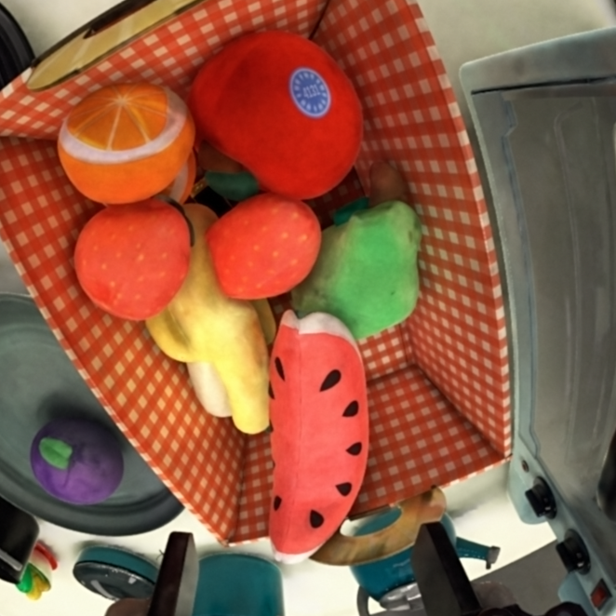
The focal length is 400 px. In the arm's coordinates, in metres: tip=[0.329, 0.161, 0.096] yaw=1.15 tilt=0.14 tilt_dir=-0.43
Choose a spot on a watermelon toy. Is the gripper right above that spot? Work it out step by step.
Watermelon toy: pixel (317, 490)
Going straight down, the gripper lands at: (295, 408)
Error right in the image ~ 0.012 m
Error up in the image ~ -0.039 m
Image right, in the arm's axes = (cos(yaw), sin(yaw)) = (cos(1.15), sin(1.15)) = (0.408, 0.913)
Image up, in the arm's axes = (-sin(yaw), cos(yaw)) = (-0.913, 0.408)
Move = error right * image right + error up * image up = 0.012 * (0.408, 0.913) + (-0.039) * (-0.913, 0.408) = (0.041, -0.005) m
Goal = tip + move = (0.329, 0.161) + (0.041, -0.005) = (0.370, 0.156) m
Distance to move = sqrt(0.041**2 + (-0.005)**2) = 0.041 m
Lined up (within 0.02 m)? 0.041 >= 0.02, so no
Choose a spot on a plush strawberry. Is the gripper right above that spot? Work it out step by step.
Plush strawberry: pixel (254, 245)
Going straight down, the gripper lands at: (295, 408)
Error right in the image ~ -0.018 m
Error up in the image ~ 0.073 m
Image right, in the arm's axes = (cos(yaw), sin(yaw)) = (cos(1.15), sin(1.15)) = (0.408, 0.913)
Image up, in the arm's axes = (-sin(yaw), cos(yaw)) = (-0.913, 0.408)
Move = error right * image right + error up * image up = -0.018 * (0.408, 0.913) + 0.073 * (-0.913, 0.408) = (-0.074, 0.013) m
Goal = tip + move = (0.329, 0.161) + (-0.074, 0.013) = (0.255, 0.174) m
Distance to move = sqrt((-0.074)**2 + 0.013**2) = 0.075 m
Lined up (within 0.02 m)? 0.075 >= 0.02, so no
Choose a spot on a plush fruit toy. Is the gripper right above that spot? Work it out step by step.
Plush fruit toy: pixel (276, 87)
Going straight down, the gripper lands at: (295, 408)
Error right in the image ~ -0.009 m
Error up in the image ~ 0.136 m
Image right, in the arm's axes = (cos(yaw), sin(yaw)) = (cos(1.15), sin(1.15)) = (0.408, 0.913)
Image up, in the arm's axes = (-sin(yaw), cos(yaw)) = (-0.913, 0.408)
Move = error right * image right + error up * image up = -0.009 * (0.408, 0.913) + 0.136 * (-0.913, 0.408) = (-0.128, 0.047) m
Goal = tip + move = (0.329, 0.161) + (-0.128, 0.047) = (0.201, 0.208) m
Distance to move = sqrt((-0.128)**2 + 0.047**2) = 0.136 m
Lined up (within 0.02 m)? 0.136 >= 0.02, so no
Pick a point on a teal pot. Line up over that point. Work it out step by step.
Teal pot: pixel (250, 610)
Going straight down, the gripper lands at: (295, 408)
Error right in the image ~ -0.029 m
Error up in the image ~ -0.281 m
Image right, in the arm's axes = (cos(yaw), sin(yaw)) = (cos(1.15), sin(1.15)) = (0.408, 0.913)
Image up, in the arm's axes = (-sin(yaw), cos(yaw)) = (-0.913, 0.408)
Move = error right * image right + error up * image up = -0.029 * (0.408, 0.913) + (-0.281) * (-0.913, 0.408) = (0.245, -0.141) m
Goal = tip + move = (0.329, 0.161) + (0.245, -0.141) = (0.574, 0.020) m
Distance to move = sqrt(0.245**2 + (-0.141)**2) = 0.283 m
Already lined up (within 0.02 m)? 0.283 >= 0.02, so no
